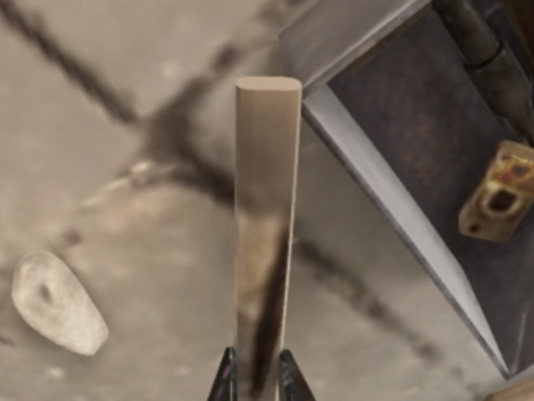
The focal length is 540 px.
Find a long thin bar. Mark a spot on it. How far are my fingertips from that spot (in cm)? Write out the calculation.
Where the fingertips would meet: at (256, 349), depth ≈ 12.2 cm
Long thin bar: at (257, 331), depth ≈ 11.1 cm
Forward = object depth − fingertip depth = 11.1 − 12.2 = -1.1 cm
Right of the fingertips ≈ 0.0 cm
Down from the fingertips ≈ -0.8 cm
Total distance = √(forward² + right² + down²) = √((-1.1)² + 0.0² + (-0.8)²) = 1.4 cm
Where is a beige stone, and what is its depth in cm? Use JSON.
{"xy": [56, 300], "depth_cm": 20.0}
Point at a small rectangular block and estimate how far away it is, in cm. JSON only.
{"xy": [503, 209], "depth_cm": 17.5}
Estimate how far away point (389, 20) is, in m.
0.104
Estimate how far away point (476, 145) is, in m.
0.180
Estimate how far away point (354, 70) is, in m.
0.154
